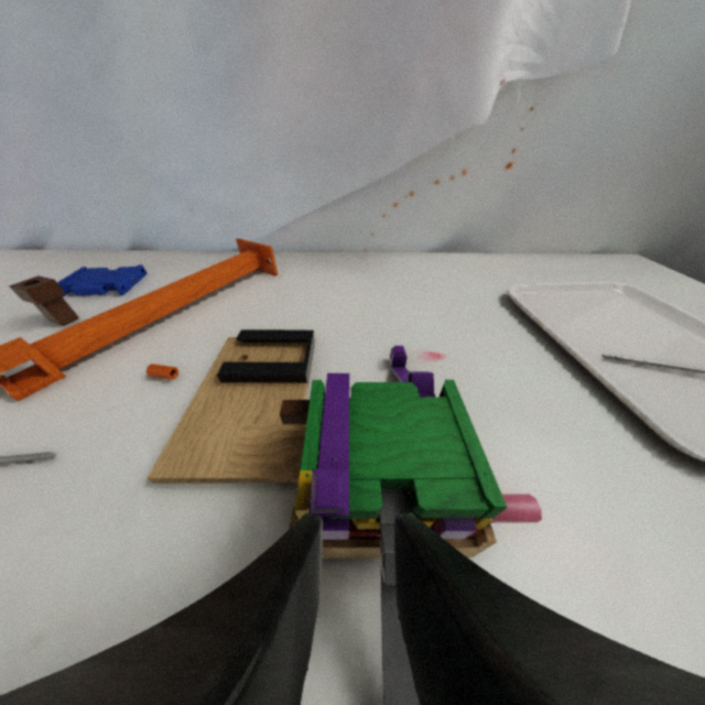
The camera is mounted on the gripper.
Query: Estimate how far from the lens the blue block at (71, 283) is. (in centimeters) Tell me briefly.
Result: About 34.1 centimeters from the camera.
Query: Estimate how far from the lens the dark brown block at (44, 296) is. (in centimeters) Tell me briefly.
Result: About 26.8 centimeters from the camera.
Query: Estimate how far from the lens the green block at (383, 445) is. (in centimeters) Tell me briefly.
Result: About 12.0 centimeters from the camera.
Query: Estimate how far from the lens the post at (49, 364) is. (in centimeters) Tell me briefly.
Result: About 22.1 centimeters from the camera.
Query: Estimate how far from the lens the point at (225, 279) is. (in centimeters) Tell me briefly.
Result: About 34.8 centimeters from the camera.
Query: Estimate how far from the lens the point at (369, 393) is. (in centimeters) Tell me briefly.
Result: About 14.4 centimeters from the camera.
